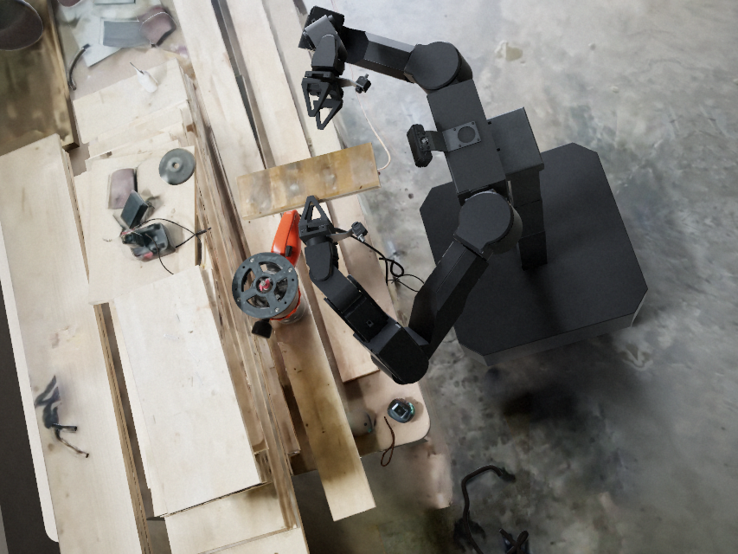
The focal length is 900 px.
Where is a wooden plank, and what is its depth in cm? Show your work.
Position in the image: (275, 183)
Edge pixels: (238, 199), (376, 165)
Size in pixels = sqrt((376 - 238)**2 + (199 - 165)**2) = 142 px
Actual size ~ 31.3 cm
Distance from the camera = focal length * actual size / size in pixels = 900 * 31.3 / 142 = 198.4 cm
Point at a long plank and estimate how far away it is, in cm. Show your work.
Position in the image: (298, 352)
Edge pixels: (296, 399), (336, 386)
Size in pixels = sqrt((336 - 296)**2 + (399 - 386)**2) = 42 px
Actual size ~ 11.1 cm
Distance from the camera = focal length * actual size / size in pixels = 900 * 11.1 / 42 = 237.9 cm
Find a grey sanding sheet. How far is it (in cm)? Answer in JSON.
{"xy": [132, 31], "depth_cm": 285.5}
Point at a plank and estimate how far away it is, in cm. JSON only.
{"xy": [51, 300], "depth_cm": 258.6}
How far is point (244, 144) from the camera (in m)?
2.565
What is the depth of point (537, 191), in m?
2.291
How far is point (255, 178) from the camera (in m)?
2.015
